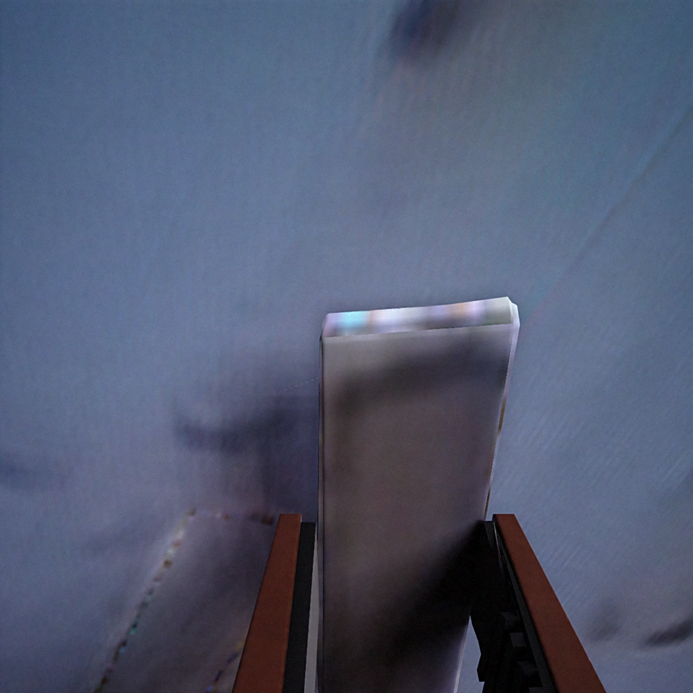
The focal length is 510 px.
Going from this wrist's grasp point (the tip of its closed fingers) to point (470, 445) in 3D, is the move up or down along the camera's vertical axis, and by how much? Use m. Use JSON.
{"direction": "up", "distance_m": 0.028}

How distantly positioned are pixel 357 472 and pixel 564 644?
42mm

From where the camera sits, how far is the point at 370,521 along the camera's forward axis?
0.327 ft

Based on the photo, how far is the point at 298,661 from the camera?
0.07m

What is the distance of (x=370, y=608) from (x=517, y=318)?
0.07 meters

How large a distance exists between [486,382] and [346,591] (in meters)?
0.06

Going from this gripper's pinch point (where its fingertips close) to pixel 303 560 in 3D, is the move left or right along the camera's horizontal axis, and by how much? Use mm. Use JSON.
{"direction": "left", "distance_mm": 18}

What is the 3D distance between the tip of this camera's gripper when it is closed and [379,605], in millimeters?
12

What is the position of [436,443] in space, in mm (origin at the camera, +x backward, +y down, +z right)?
(-91, 17, 16)

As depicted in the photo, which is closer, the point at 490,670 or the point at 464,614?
the point at 490,670

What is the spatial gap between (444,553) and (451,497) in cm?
1.5

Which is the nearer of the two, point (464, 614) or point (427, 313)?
point (427, 313)

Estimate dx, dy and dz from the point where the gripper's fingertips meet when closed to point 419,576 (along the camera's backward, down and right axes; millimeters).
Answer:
(-1, 3, 5)

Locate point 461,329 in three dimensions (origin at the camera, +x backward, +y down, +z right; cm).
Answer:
(-8.2, -0.3, 1.9)

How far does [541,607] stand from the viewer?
0.08 metres

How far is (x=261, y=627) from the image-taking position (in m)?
0.08

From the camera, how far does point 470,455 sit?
93 mm

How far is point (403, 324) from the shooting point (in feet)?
0.27

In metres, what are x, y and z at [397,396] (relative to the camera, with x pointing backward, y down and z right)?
(-0.087, 0.009, 0.009)

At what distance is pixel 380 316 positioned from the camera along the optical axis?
0.09 meters

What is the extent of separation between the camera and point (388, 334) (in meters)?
0.08

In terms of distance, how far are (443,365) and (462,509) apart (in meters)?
0.03

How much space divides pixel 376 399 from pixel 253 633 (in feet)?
0.13

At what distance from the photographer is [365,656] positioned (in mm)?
118
